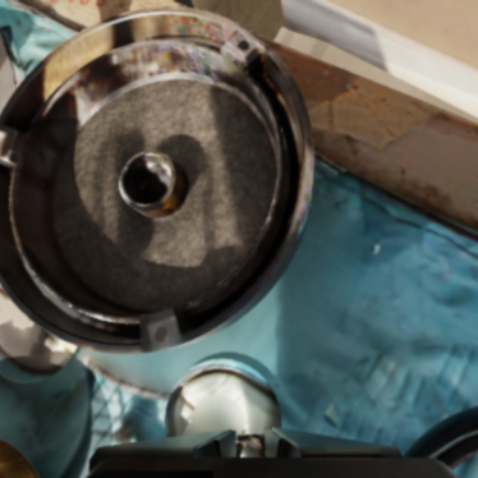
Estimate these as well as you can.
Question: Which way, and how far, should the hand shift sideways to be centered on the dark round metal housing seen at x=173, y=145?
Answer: The TCP must translate sideways to align with the dark round metal housing, by 5.0 centimetres to the left.

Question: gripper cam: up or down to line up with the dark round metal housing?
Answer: Judging by the wrist camera, the tool tip reaches alignment with the dark round metal housing by moving up.

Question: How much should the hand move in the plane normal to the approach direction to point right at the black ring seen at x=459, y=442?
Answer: Aligning the claw with the black ring seen at x=459, y=442 in the gripper's frame takes 9.5 centimetres to the right and 1.1 centimetres down.

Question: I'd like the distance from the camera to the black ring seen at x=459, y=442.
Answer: Looking through the camera, the black ring seen at x=459, y=442 is about 18.1 centimetres away.

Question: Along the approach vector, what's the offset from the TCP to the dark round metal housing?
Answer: To be level with the dark round metal housing, the gripper must still advance 8.9 centimetres.

